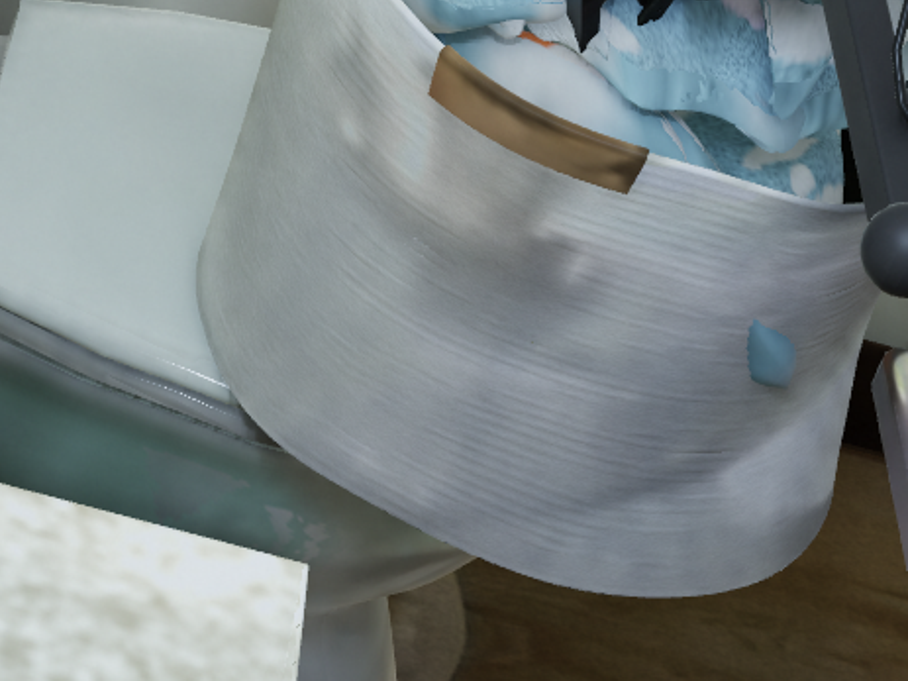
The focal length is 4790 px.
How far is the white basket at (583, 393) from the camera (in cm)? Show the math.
Physical span: about 45.1 cm
Edges: (257, 76), (823, 523)
Span in pixels = sqrt((823 - 257)^2 + (523 - 76)^2) = 721 px
Depth = focal length * physical span / span in pixels = 4790 * 45.1 / 721 = 299.6 cm
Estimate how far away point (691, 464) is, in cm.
279.8
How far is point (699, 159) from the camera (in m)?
2.67
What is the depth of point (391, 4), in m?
2.65
